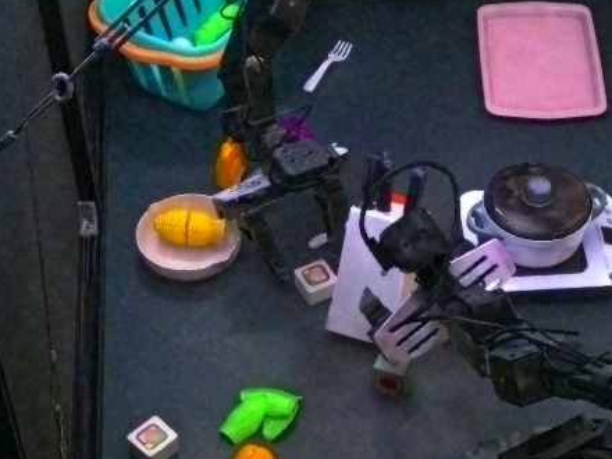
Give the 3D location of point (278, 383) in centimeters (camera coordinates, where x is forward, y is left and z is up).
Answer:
(147.4, 2.8, -16.0)

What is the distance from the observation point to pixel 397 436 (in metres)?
1.422

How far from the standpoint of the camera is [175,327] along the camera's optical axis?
1.530 meters

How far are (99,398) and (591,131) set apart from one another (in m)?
0.686

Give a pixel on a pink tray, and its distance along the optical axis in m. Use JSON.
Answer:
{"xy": [523, 42], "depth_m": 1.840}

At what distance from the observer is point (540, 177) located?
150.7 centimetres

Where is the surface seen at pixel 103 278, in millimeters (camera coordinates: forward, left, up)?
(1584, 225, -55)

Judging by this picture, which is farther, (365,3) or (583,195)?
(365,3)

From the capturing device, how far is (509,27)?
6.111 ft

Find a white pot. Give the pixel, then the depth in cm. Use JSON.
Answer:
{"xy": [559, 249], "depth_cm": 149.7}

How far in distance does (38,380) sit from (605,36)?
959 mm

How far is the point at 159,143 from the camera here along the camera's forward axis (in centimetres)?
173.1

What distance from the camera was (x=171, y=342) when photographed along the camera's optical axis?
59.67 inches

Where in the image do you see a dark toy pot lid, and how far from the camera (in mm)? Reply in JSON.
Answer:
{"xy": [520, 194], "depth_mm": 1512}

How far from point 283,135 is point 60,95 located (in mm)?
235

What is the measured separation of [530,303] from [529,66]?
39.9 centimetres

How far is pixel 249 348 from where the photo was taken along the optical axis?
1.507m

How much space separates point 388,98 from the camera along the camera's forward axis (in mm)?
1777

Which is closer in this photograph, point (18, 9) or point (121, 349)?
point (18, 9)

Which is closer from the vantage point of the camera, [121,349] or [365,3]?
[121,349]
